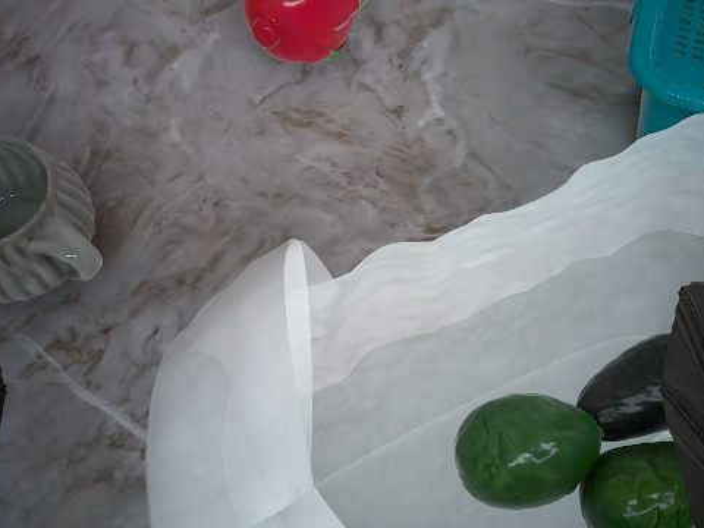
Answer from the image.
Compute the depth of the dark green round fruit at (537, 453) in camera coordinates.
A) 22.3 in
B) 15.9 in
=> B
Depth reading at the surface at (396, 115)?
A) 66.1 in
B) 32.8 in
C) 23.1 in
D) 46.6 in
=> C
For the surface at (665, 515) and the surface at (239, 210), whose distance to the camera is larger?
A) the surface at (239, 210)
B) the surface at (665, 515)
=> A
